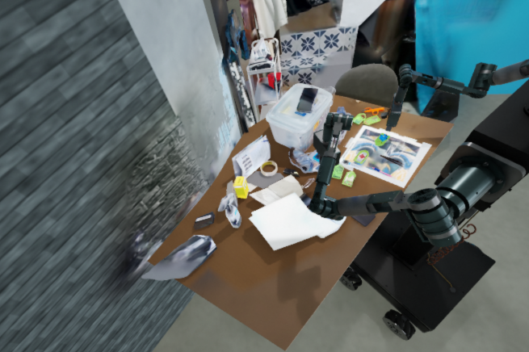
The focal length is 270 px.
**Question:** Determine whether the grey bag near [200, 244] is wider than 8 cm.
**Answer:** yes

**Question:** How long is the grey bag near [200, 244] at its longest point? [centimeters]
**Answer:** 31 cm

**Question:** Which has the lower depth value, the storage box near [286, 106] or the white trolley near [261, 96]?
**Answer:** the storage box

